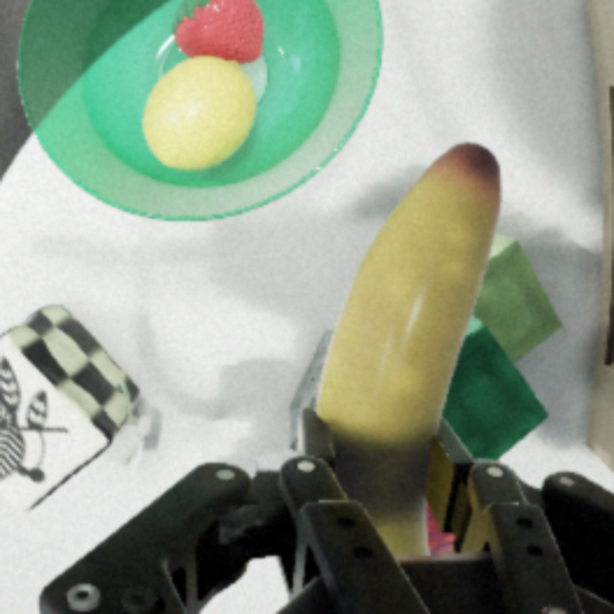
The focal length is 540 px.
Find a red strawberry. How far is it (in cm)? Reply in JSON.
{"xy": [231, 10], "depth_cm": 21.5}
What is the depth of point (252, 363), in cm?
31.6
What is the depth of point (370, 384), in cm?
14.0
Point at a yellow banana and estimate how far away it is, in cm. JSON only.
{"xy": [417, 245], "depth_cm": 13.4}
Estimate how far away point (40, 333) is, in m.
0.258
